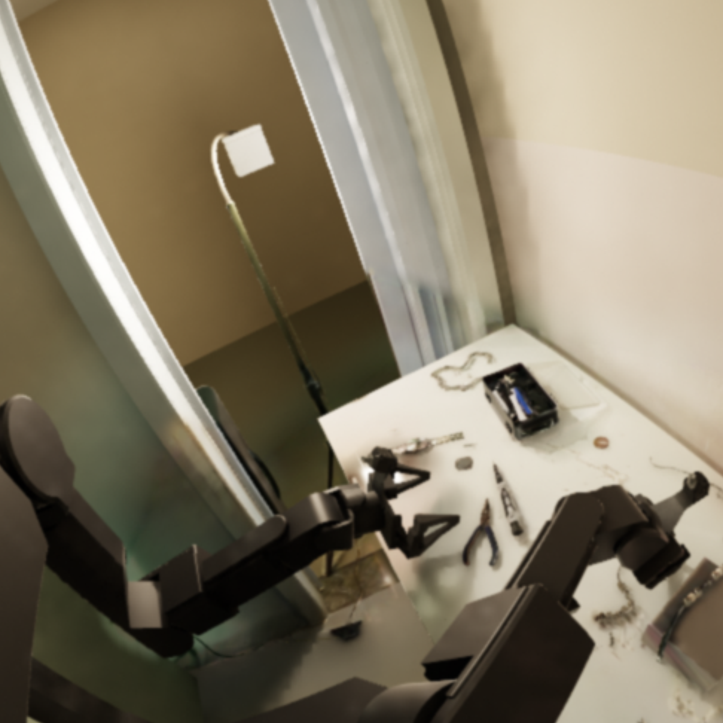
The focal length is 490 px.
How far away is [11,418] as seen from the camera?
39.1 cm

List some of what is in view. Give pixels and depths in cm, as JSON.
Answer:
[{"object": "silver box", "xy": [720, 637], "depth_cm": 38.4}, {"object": "black case", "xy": [551, 393], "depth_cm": 83.6}]

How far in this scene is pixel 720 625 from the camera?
39.5cm

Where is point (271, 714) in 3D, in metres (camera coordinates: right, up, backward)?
(-0.233, -0.897, -0.993)

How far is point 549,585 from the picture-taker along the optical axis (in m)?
0.350

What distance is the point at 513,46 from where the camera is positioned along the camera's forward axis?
2.225 feet

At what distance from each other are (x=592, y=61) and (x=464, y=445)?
674mm

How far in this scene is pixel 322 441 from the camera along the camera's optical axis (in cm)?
222.7

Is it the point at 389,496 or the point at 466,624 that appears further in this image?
the point at 389,496

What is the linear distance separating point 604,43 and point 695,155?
0.653 ft

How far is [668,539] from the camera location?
0.458 meters

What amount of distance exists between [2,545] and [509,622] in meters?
0.404

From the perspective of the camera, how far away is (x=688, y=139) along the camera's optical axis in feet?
1.546

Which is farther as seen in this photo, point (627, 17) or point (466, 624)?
point (627, 17)

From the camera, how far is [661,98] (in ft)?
1.564

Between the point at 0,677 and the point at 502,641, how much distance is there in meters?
0.355

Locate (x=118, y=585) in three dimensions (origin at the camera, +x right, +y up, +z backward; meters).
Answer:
(-0.308, -0.280, -0.514)

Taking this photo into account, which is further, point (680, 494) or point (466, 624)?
point (680, 494)
